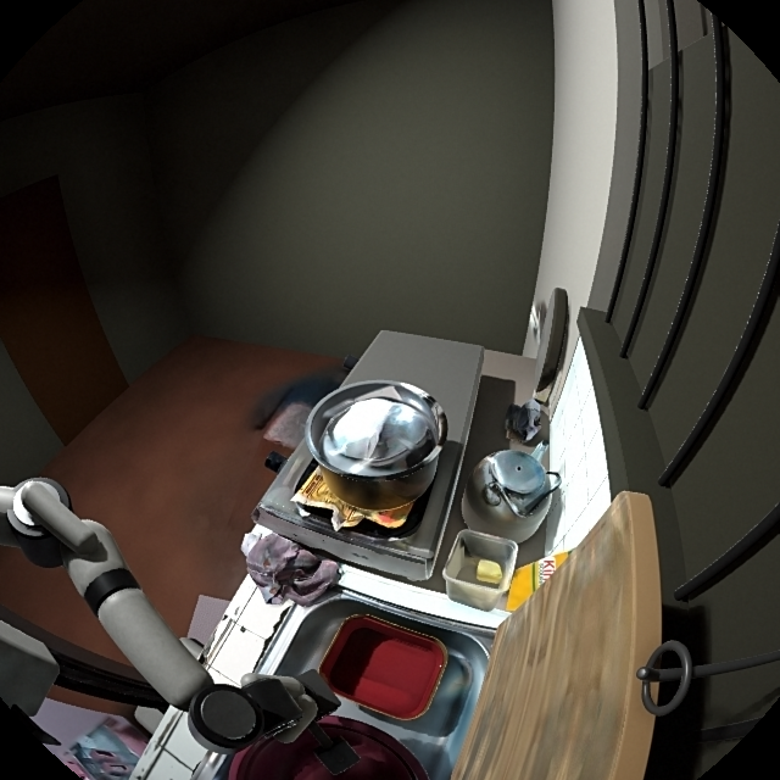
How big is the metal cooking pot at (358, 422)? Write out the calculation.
True size ≈ 21.5 cm
Edges: (321, 472), (443, 411)
Size in pixels = √((443 - 321)² + (472 - 411)²) = 136 px
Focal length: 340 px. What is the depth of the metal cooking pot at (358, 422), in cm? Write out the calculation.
Depth = focal length · true size / size in pixels = 340 · 21.5 / 136 = 53.8 cm
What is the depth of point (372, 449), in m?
0.510
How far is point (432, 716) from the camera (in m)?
0.429
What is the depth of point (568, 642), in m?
0.150
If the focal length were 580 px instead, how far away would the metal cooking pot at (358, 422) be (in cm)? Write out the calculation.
Depth = focal length · true size / size in pixels = 580 · 21.5 / 136 = 91.7 cm
